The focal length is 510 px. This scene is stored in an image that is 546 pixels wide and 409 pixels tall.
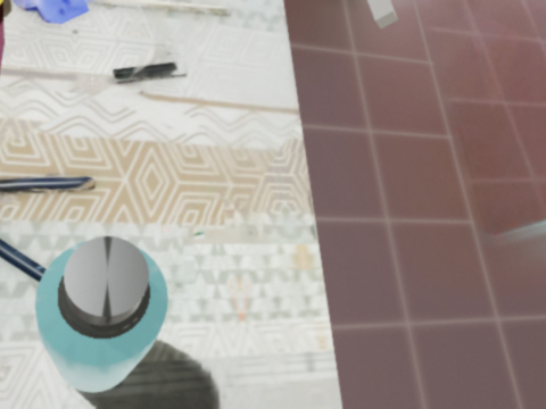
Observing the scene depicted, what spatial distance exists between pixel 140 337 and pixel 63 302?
51mm

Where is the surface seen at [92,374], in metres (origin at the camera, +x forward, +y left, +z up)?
(0.323, 0.118, -0.110)

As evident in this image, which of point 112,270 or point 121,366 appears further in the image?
point 121,366

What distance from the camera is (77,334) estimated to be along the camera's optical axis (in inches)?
11.06

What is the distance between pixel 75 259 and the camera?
254 millimetres

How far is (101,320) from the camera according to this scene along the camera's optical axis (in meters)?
0.260

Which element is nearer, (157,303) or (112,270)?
(112,270)

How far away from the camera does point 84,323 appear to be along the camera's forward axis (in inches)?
10.67

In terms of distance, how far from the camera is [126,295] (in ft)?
0.840

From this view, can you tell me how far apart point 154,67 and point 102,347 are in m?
0.483

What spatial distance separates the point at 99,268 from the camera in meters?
0.257

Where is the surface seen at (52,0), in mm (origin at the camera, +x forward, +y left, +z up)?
(680, 303, 278)

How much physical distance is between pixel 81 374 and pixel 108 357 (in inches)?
2.08

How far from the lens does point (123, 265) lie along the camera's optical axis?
261 mm

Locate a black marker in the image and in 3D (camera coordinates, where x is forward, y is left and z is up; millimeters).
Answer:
[134, 74], at (673, 188, 174)

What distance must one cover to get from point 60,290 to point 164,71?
0.476 m

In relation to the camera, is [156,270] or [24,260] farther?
[24,260]

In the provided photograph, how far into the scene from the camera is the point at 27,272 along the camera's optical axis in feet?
1.763
